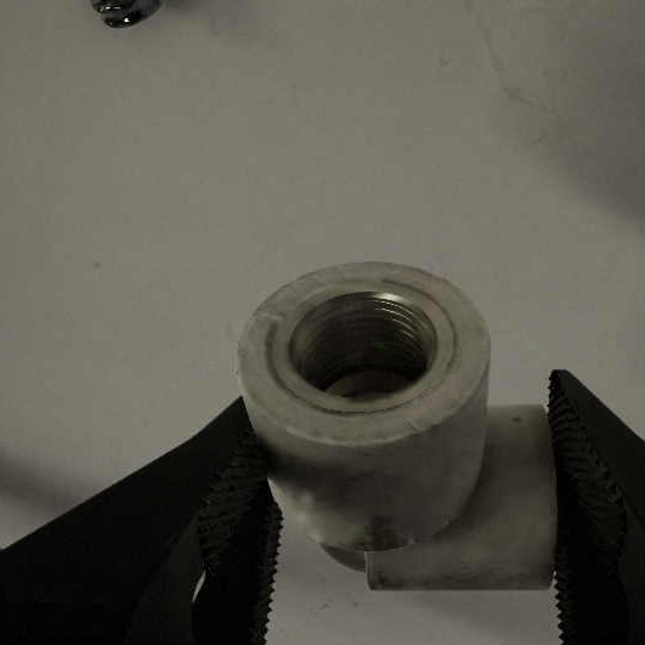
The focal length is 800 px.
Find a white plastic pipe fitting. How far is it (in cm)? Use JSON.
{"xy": [420, 468], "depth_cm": 11.2}
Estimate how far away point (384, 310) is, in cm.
12.7
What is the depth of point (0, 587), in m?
0.08
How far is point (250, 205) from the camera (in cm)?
25.6
